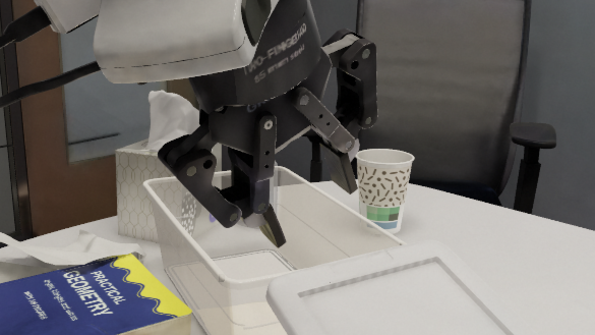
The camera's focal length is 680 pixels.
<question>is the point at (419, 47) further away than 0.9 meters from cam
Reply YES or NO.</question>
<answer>YES</answer>
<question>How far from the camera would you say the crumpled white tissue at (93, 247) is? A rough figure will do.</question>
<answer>About 0.9 meters.</answer>
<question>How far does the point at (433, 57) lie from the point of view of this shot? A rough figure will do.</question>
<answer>2.0 meters, roughly.</answer>
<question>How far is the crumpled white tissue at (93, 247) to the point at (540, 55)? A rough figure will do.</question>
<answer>~1.7 meters</answer>
